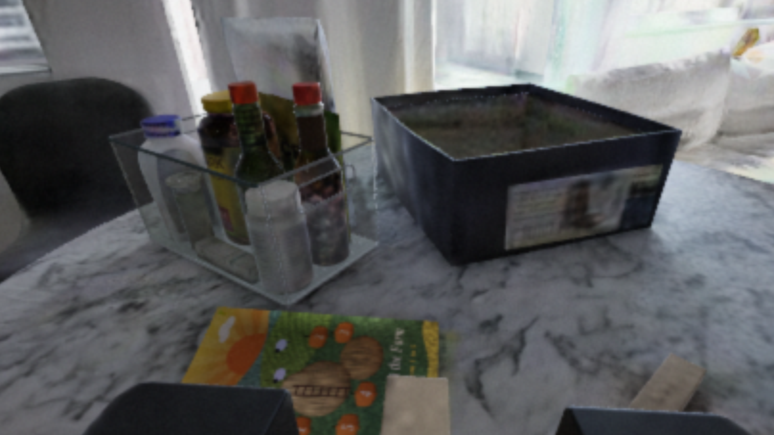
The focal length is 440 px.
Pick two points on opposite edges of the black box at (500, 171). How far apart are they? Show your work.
True size ~ 34.6 cm
Edges: (387, 184), (674, 153)
Apparent size = sqrt((674 - 387)**2 + (184 - 153)**2) = 289 px
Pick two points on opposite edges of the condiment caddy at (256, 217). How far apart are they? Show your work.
True size ~ 27.1 cm
Edges: (141, 217), (377, 219)
Apparent size = sqrt((377 - 141)**2 + (219 - 217)**2) = 236 px
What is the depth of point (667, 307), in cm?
40.2
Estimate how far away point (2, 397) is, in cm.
33.1
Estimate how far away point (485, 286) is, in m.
0.436
